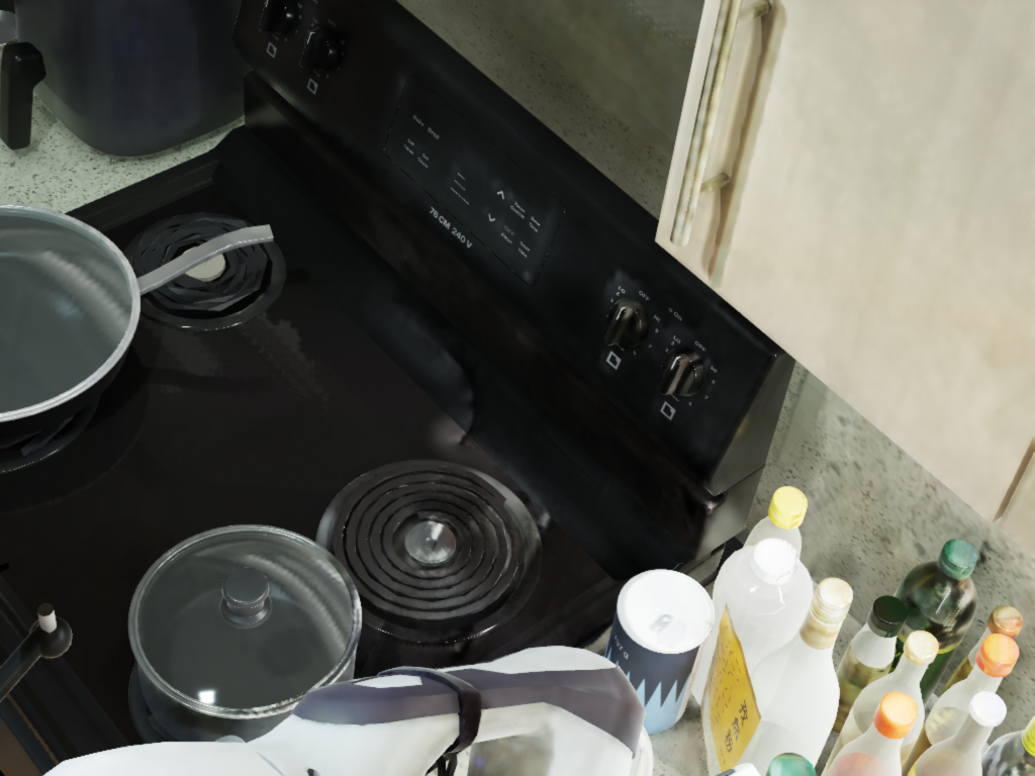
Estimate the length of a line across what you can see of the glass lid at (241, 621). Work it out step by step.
True span ≈ 19.4 cm
Endpoints: (128, 621), (361, 621)
Span in pixels = 361 - 128 = 233 px
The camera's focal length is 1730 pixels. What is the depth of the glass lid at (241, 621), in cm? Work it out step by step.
Distance from the camera = focal length × true span / span in pixels = 1730 × 19.4 / 233 = 144.0 cm
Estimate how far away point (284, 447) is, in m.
1.727
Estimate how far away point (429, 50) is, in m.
1.704
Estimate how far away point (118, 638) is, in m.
1.562
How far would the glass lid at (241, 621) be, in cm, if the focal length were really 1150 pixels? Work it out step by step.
Distance from the camera = focal length × true span / span in pixels = 1150 × 19.4 / 233 = 95.8 cm
